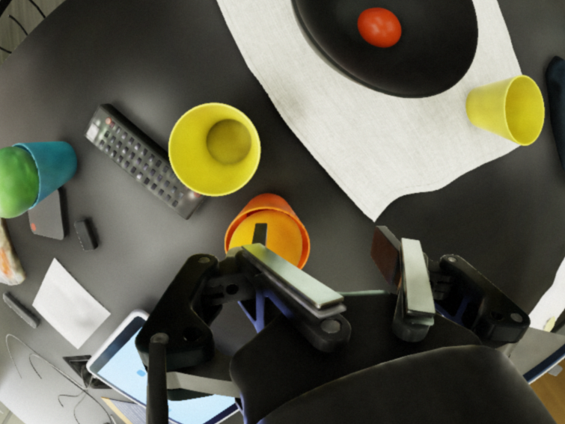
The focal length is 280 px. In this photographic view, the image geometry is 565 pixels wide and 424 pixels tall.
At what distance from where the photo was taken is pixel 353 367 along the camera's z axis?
0.214ft

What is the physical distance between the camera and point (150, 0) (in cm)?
22.7

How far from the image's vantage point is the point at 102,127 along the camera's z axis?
0.257 m

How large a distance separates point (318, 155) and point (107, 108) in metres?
0.248

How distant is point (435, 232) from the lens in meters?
0.339

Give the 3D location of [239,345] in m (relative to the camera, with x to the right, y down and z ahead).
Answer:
(-0.069, 0.212, 0.400)

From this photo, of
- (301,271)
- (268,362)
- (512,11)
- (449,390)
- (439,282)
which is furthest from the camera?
(512,11)

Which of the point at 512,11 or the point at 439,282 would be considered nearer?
the point at 439,282

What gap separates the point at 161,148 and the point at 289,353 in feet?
0.915

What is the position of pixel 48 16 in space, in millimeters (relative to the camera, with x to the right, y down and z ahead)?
(-328, -273, 213)

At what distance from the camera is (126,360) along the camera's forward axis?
13.52 inches

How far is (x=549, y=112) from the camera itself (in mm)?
273

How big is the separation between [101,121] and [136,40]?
103mm

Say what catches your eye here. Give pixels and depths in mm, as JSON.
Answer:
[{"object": "yellow cup", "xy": [518, 119], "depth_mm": 236}, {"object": "blue cup", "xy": [52, 176], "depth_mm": 237}, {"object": "black remote", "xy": [114, 127], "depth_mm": 259}, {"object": "white paper", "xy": [80, 320], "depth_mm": 386}, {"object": "small red fruit", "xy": [376, 23], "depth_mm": 198}]

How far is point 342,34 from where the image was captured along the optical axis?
0.756 feet

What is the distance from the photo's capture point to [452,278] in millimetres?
116

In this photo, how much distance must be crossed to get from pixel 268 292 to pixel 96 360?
44.1 centimetres

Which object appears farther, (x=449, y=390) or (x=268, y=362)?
(x=268, y=362)
